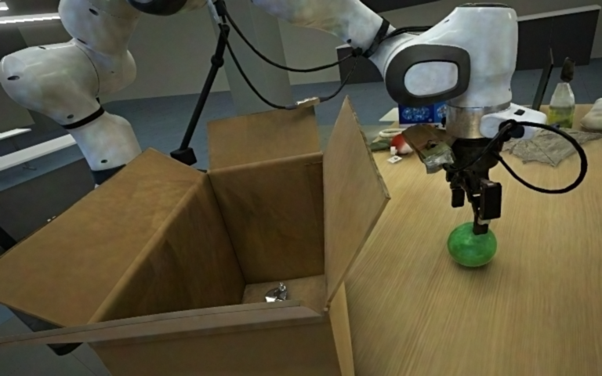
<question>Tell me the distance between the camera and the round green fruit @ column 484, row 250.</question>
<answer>roughly 0.571 m</answer>
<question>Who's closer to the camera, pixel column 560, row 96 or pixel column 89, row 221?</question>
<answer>pixel column 89, row 221</answer>
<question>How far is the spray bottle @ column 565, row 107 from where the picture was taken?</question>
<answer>roughly 0.995 m</answer>
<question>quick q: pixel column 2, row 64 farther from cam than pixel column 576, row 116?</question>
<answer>no</answer>
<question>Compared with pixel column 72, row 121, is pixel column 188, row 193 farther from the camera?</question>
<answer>no</answer>
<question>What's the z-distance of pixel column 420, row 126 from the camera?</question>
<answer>roughly 0.550 m</answer>
